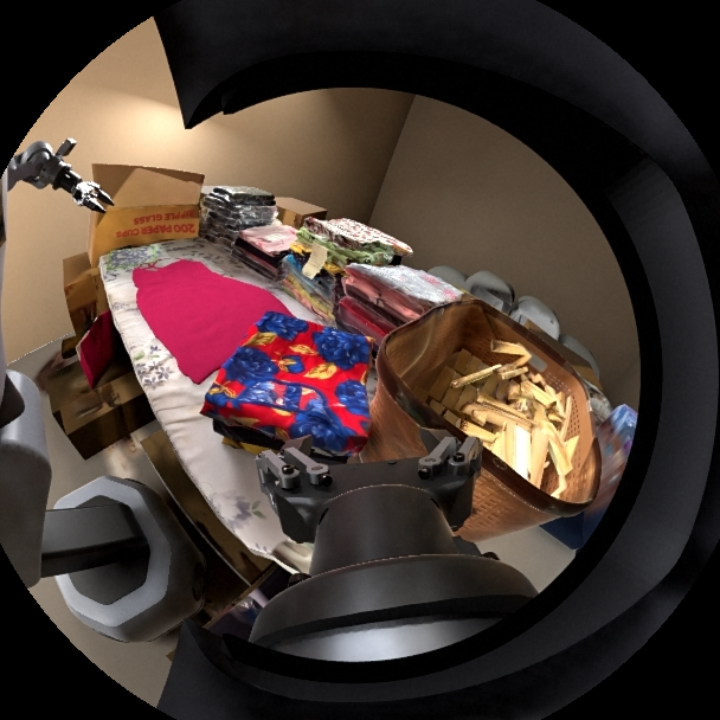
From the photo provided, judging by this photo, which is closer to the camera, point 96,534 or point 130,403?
point 96,534

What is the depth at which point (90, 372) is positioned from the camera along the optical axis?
0.741m

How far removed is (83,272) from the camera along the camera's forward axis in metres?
0.787

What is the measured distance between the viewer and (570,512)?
228mm

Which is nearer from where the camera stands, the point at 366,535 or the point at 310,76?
the point at 310,76

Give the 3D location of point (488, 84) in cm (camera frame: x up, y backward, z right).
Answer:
(1.6, -0.9, 0.7)

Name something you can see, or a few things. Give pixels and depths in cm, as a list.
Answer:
- folded clothes [397, 321]: 58.5 cm
- grey packet [435, 287]: 67.4 cm

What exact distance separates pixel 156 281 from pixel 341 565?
975 mm

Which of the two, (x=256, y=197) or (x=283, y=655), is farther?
(x=256, y=197)

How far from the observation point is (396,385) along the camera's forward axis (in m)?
0.312

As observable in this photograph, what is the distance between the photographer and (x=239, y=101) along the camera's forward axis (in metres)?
0.009

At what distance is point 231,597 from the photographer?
63.6cm

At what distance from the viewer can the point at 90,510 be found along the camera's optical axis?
0.382m

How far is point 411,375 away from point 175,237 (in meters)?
1.215

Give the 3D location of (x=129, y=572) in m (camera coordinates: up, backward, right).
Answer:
(-0.563, -0.391, -0.610)

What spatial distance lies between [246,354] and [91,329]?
0.881 metres

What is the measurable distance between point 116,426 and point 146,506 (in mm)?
533

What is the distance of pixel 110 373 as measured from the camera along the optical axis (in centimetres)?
93.6
